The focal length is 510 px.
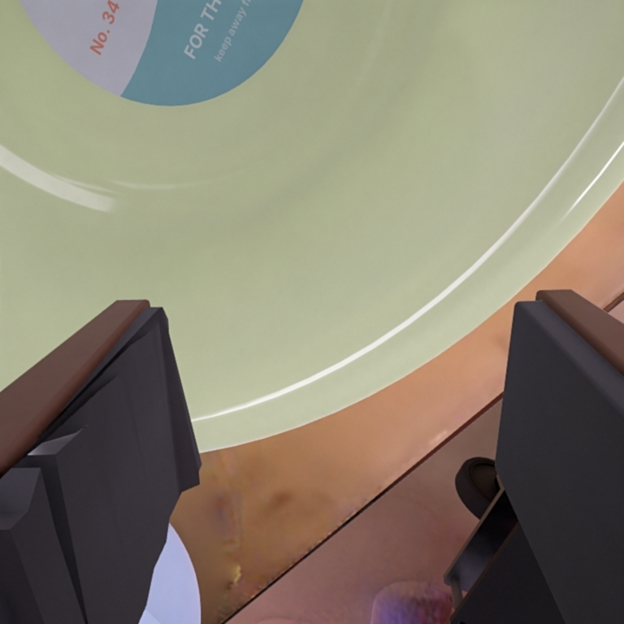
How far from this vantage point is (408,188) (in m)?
0.17

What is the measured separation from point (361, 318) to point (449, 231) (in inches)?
1.26

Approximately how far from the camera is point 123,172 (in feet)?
0.83

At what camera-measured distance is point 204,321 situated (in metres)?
0.18

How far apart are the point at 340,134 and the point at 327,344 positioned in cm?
12.4

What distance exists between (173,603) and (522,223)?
0.32 meters

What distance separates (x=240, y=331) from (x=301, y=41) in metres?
0.14

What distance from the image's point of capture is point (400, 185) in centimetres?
17.1

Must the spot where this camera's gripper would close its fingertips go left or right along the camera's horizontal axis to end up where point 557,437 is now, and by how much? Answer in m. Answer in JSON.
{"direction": "right", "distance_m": 0.021}

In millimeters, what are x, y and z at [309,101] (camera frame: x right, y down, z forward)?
(-1, -96, 233)

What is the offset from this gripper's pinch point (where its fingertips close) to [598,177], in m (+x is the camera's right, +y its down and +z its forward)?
(0.057, -0.039, 0.041)

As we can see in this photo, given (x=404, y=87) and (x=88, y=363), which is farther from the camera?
(x=404, y=87)

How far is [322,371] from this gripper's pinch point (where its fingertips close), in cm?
7.0

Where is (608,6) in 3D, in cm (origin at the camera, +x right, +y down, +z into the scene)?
(6.3, -6.5, 10.8)

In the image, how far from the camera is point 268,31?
224mm

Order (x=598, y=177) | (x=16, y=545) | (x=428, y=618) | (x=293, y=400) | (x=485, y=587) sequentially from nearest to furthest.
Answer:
(x=16, y=545), (x=598, y=177), (x=293, y=400), (x=485, y=587), (x=428, y=618)

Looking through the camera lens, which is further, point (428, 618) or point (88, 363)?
point (428, 618)

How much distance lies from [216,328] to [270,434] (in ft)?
0.15

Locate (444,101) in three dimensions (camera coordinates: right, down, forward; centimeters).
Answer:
(4.5, -7.1, 17.3)

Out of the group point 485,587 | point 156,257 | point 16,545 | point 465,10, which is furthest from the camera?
point 485,587

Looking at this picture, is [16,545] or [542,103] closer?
[16,545]

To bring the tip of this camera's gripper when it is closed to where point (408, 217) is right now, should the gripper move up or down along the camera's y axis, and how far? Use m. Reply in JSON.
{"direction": "up", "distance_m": 0.039}

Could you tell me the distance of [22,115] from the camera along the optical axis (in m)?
0.25

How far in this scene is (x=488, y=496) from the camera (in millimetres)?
1089

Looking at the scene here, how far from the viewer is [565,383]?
0.05m

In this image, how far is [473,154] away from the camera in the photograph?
0.14 m

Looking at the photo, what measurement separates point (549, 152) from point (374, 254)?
0.06 m
